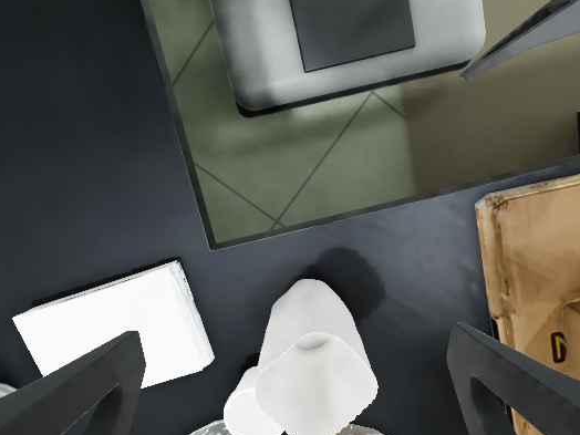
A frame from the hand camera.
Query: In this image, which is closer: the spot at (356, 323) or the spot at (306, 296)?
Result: The spot at (306, 296) is nearer.
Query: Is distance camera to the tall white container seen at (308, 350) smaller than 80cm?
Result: yes
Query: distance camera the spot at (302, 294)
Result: Roughly 30.1cm from the viewpoint.
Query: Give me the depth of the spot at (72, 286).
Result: The spot at (72, 286) sits about 34.2cm away.
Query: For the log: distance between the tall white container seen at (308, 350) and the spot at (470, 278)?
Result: They're about 15.8cm apart.
